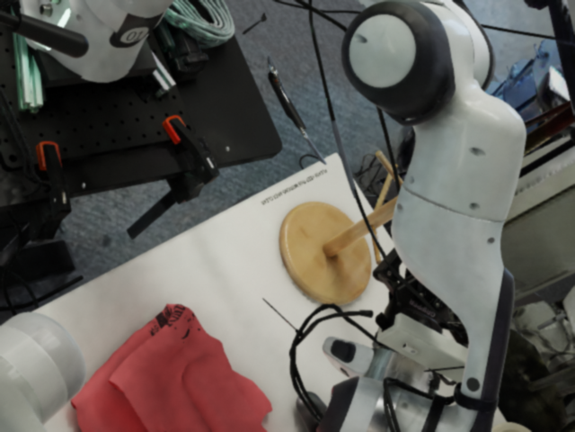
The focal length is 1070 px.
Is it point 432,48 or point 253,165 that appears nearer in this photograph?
point 432,48

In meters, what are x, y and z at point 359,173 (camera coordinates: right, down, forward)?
(0.163, -0.096, 2.405)

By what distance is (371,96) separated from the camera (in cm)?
102.1

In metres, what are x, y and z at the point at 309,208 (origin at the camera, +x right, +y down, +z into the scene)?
(0.033, -0.012, 1.618)

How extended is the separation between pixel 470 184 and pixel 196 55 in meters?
0.651

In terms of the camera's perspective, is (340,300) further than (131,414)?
Yes

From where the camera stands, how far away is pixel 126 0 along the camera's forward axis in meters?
1.305

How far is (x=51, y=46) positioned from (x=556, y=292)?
232.9 cm

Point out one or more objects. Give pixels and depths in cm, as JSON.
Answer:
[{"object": "wooden mug tree", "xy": [325, 249], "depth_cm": 159.3}]

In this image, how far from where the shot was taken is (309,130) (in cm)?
274.8

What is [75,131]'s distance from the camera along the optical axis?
4.666 ft

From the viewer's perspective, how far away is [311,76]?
111.52 inches

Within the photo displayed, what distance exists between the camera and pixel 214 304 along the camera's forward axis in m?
1.469

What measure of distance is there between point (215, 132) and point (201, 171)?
10.2cm

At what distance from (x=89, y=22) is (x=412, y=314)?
1.784ft

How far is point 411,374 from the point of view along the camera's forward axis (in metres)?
1.215

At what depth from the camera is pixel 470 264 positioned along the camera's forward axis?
3.433 feet

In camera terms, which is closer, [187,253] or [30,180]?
[30,180]
